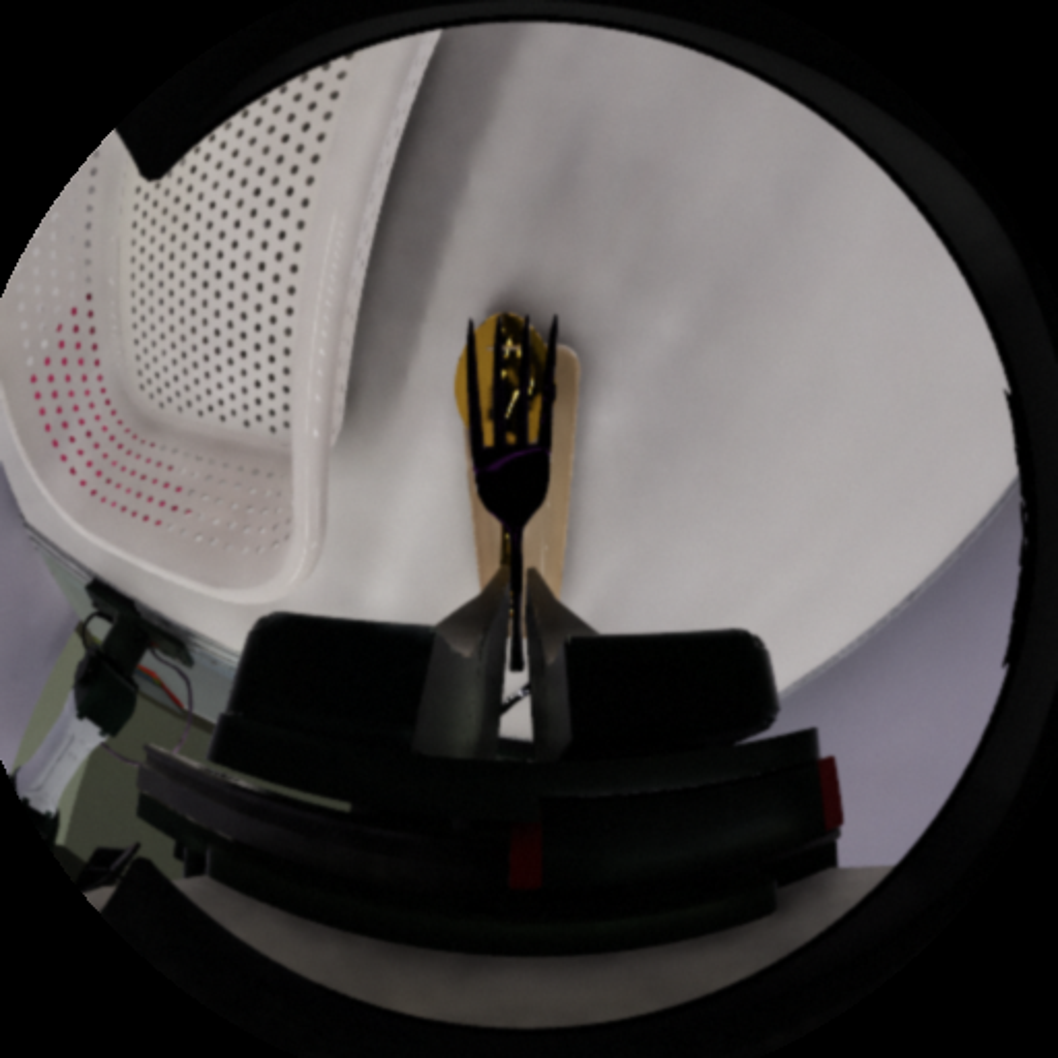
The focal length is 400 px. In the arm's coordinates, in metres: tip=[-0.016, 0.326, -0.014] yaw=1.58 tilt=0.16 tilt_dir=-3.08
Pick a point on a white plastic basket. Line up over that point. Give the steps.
White plastic basket: pixel (383, 112)
Going straight down, the gripper lands at: (522, 454)
Error right in the image ~ -0.027 m
Error up in the image ~ 0.136 m
Image right, in the arm's axes = (cos(yaw), sin(yaw)) = (cos(1.58), sin(1.58)) = (-0.009, 1.000)
Image up, in the arm's axes = (-sin(yaw), cos(yaw)) = (-1.000, -0.009)
Move = error right * image right + error up * image up = -0.027 * (-0.009, 1.000) + 0.136 * (-1.000, -0.009) = (-0.136, -0.028) m
New position = tip + move = (-0.016, 0.326) + (-0.136, -0.028) = (-0.152, 0.298) m
Distance to move = sqrt((-0.136)**2 + (-0.028)**2) = 0.139 m
Lined up before moving (within 0.02 m)? 0.139 >= 0.02, so no
